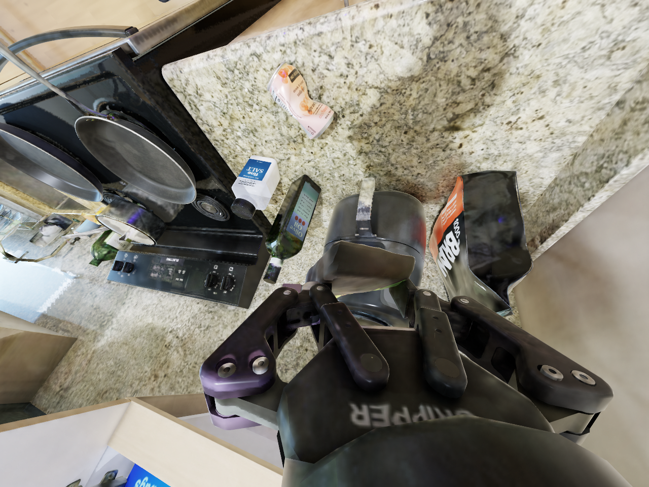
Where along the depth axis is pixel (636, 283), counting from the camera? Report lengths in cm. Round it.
approx. 29 cm

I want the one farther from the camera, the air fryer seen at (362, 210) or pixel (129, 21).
pixel (129, 21)

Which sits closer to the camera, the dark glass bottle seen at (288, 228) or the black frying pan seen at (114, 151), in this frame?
the dark glass bottle

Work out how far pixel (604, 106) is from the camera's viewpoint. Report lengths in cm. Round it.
approx. 32 cm

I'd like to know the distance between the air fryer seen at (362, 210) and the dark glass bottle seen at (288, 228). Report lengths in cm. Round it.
approx. 18 cm

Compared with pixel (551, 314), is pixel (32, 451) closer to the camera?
yes

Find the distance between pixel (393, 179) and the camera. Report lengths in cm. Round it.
approx. 53 cm

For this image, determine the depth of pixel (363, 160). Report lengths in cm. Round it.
approx. 50 cm

